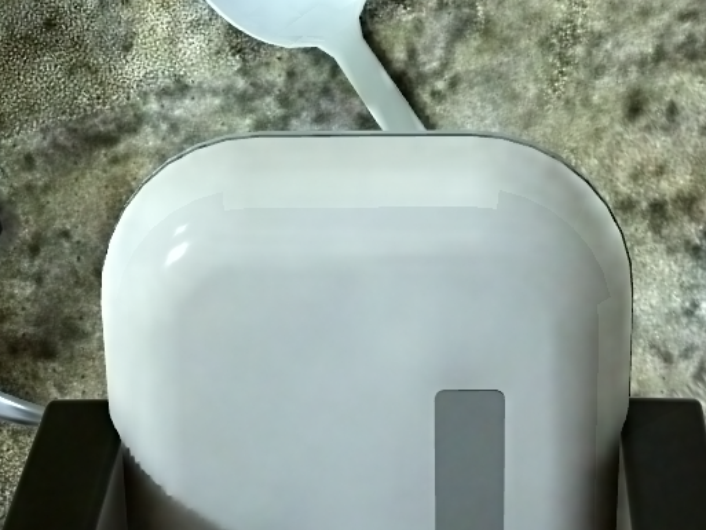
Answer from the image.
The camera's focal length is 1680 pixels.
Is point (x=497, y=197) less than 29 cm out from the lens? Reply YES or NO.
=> YES.
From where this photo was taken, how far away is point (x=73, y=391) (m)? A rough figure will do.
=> That's 0.39 m.
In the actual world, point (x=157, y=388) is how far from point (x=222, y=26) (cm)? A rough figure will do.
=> 24 cm
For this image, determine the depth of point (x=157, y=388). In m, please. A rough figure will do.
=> Roughly 0.13 m.
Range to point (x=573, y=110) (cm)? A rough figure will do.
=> 37 cm or so.
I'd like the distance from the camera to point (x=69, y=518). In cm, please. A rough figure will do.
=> The depth is 13 cm.
